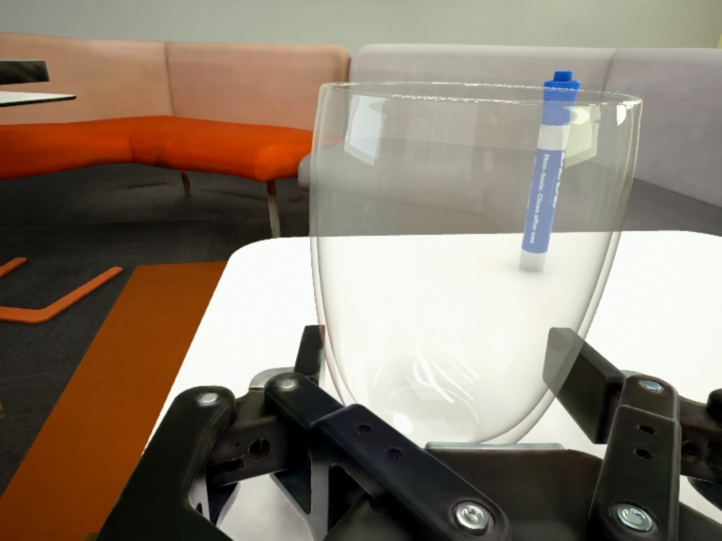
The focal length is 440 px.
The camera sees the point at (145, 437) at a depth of 96 centimeters.
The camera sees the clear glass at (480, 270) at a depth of 9 centimeters.
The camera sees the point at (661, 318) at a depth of 24 centimeters.
